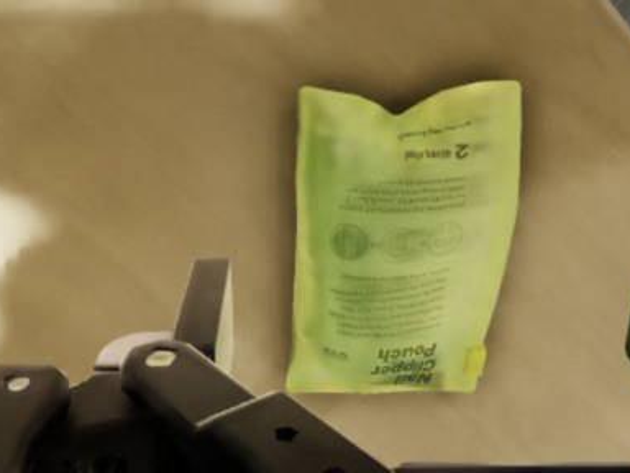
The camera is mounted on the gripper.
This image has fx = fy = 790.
Query: How far away does the green packet at column 366, row 263 sit from the point where this was shot in inches? Digits only.
Result: 8.3
Query: What is the distance between the camera and pixel column 133, row 316 in inches? Digits only.
Result: 9.5
Query: Estimate depth: pixel column 534, row 281. Report lengths in inches. Digits only.
Result: 9.4
Query: Can you measure the green packet at column 366, row 263 to pixel column 534, row 281 in inches? Digits only.
Result: 2.4
Query: How much farther away does pixel column 502, row 421 sit than pixel column 299, row 270 in inches? Digits only.
Result: 1.4
Query: Between pixel column 133, row 316 and pixel column 200, row 291, what's the distance in inches? Digits only.
Result: 4.3
